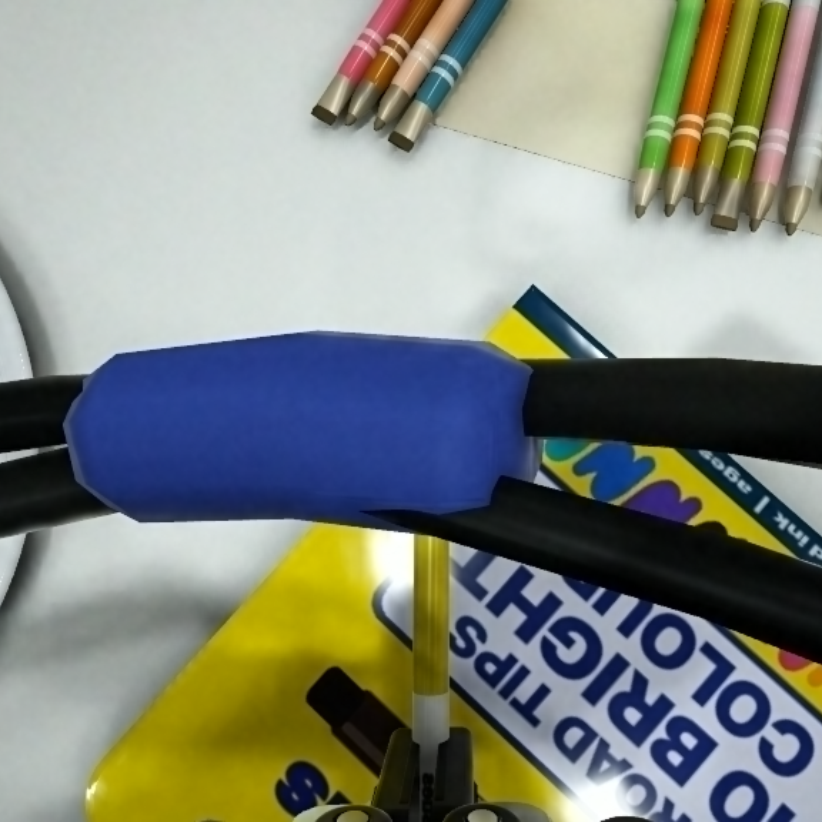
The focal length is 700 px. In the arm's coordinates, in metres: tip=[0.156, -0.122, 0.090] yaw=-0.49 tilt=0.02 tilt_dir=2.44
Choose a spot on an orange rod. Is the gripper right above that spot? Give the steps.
Orange rod: at (691, 136)
Spot straight below the gripper: (437, 742)
Offset right in the picture ≈ 0.064 m
Offset up in the picture ≈ 0.150 m
Picture right, in the arm's axes = (cos(yaw), sin(yaw)) = (cos(-0.49), sin(-0.49)) = (0.882, -0.471)
Picture up, in the arm's axes = (-sin(yaw), cos(yaw)) = (0.471, 0.882)
Move = offset right × picture right + offset up × picture up = 0.064 × (0.882, -0.471) + 0.150 × (0.471, 0.882) = (0.127, 0.102) m
Goal = tip + move = (0.156, -0.122) + (0.127, 0.102) = (0.283, -0.020) m
Distance to move = √(0.127² + 0.102²) = 0.163 m
Lined up (within 0.02 m)? 0.163 ≥ 0.02, so no
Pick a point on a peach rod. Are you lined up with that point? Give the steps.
Peach rod: at (393, 96)
Spot straight below the gripper: (437, 742)
Offset right in the picture ≈ -0.015 m
Offset up in the picture ≈ 0.161 m
Picture right, in the arm's axes = (cos(yaw), sin(yaw)) = (cos(-0.49), sin(-0.49)) = (0.882, -0.471)
Picture up, in the arm's axes = (-sin(yaw), cos(yaw)) = (0.471, 0.882)
Move = offset right × picture right + offset up × picture up = -0.015 × (0.882, -0.471) + 0.161 × (0.471, 0.882) = (0.063, 0.149) m
Goal = tip + move = (0.156, -0.122) + (0.063, 0.149) = (0.219, 0.027) m
Distance to move = √(0.063² + 0.149²) = 0.162 m
Lined up (within 0.02 m)? 0.162 ≥ 0.02, so no
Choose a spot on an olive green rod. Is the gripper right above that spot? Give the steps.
Olive green rod: at (768, 32)
Spot straight below the gripper: (437, 742)
Offset right in the picture ≈ 0.085 m
Offset up in the picture ≈ 0.179 m
Picture right, in the arm's axes = (cos(yaw), sin(yaw)) = (cos(-0.49), sin(-0.49)) = (0.882, -0.471)
Picture up, in the arm's axes = (-sin(yaw), cos(yaw)) = (0.471, 0.882)
Move = offset right × picture right + offset up × picture up = 0.085 × (0.882, -0.471) + 0.179 × (0.471, 0.882) = (0.159, 0.118) m
Goal = tip + move = (0.156, -0.122) + (0.159, 0.118) = (0.315, -0.004) m
Distance to move = √(0.159² + 0.118²) = 0.198 m
Lined up (within 0.02 m)? 0.198 ≥ 0.02, so no
